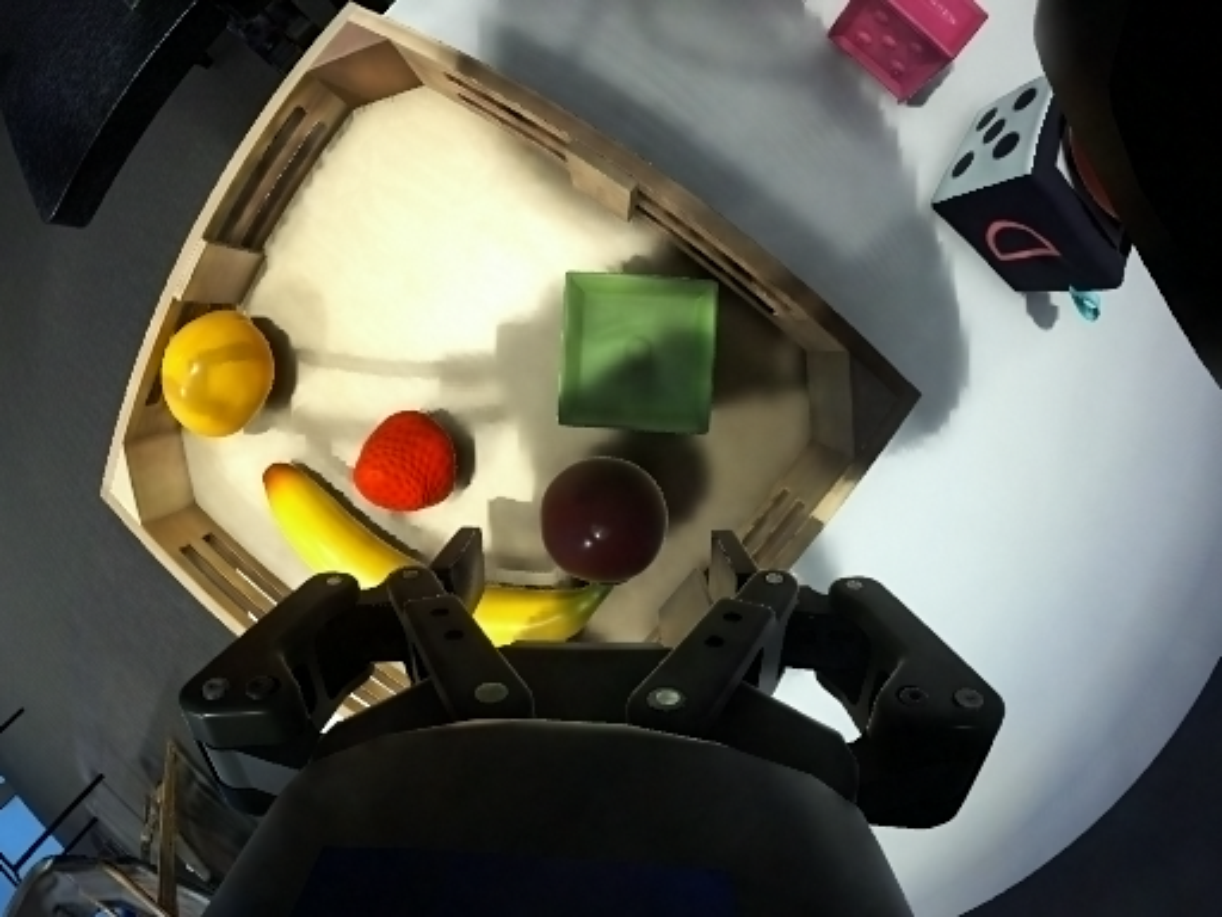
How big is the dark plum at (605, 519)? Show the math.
Real size ≈ 5.2 cm
Endpoints: (539, 519), (667, 519)
Apparent size = 667 − 539 = 128 px
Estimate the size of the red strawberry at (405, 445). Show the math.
Real size ≈ 4.1 cm
Endpoints: (405, 410), (405, 510)
Apparent size = 510 − 410 = 100 px
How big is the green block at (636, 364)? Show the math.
Real size ≈ 5.4 cm
Endpoints: (633, 429), (642, 275)
Apparent size = √((642 − 633)² + (429 − 275)²) = 154 px
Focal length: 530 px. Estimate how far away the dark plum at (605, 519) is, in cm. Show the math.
Depth = focal length × real size ÷ apparent size = 530 × 5.2 ÷ 128 = 21.5 cm
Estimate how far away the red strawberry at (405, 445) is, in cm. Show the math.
Depth = focal length × real size ÷ apparent size = 530 × 4.1 ÷ 100 = 21.7 cm
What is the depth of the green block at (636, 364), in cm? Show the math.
Depth = focal length × real size ÷ apparent size = 530 × 5.4 ÷ 154 = 18.6 cm
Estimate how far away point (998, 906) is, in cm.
42.7
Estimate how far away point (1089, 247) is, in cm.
14.9
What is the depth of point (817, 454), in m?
0.224
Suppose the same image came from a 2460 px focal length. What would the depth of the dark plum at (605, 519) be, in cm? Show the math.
Depth = focal length × real size ÷ apparent size = 2460 × 5.2 ÷ 128 = 99.9 cm
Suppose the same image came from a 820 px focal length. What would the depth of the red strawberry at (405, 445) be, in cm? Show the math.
Depth = focal length × real size ÷ apparent size = 820 × 4.1 ÷ 100 = 33.6 cm
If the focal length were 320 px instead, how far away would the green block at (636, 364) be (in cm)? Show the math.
Depth = focal length × real size ÷ apparent size = 320 × 5.4 ÷ 154 = 11.2 cm
